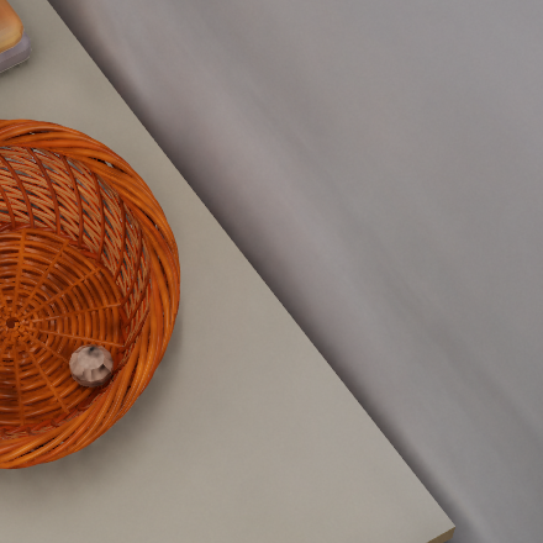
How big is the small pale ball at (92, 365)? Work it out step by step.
Real size ≈ 3.2 cm
Opposite edges: (69, 365), (113, 365)
Apparent size = 113 - 69 = 44 px
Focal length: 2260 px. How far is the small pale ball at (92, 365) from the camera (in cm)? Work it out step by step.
Distance = focal length · real size / apparent size = 2260 · 3.2 / 44 = 164.4 cm
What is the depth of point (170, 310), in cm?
162.5
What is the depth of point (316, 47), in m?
1.49
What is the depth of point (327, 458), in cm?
166.6
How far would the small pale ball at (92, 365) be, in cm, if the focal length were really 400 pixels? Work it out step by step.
Distance = focal length · real size / apparent size = 400 · 3.2 / 44 = 29.1 cm
